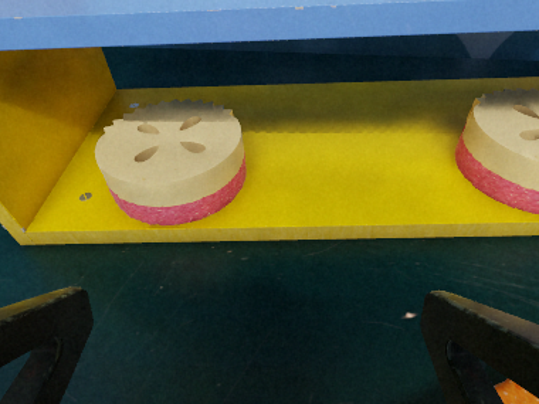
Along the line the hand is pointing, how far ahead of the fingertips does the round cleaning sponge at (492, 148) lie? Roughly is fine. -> 14 cm
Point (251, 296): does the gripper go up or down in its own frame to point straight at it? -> down
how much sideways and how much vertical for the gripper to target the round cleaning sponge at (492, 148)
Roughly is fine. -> 15 cm to the right and 2 cm up
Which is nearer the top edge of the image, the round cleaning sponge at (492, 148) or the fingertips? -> the round cleaning sponge at (492, 148)
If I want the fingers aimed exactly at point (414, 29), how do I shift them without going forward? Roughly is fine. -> 6 cm to the right and 8 cm up
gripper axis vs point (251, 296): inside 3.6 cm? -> no
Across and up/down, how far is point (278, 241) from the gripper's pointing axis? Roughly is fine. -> 1 cm to the right and 5 cm down
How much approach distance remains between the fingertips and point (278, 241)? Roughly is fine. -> 13 cm
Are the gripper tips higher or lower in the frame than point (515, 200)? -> lower
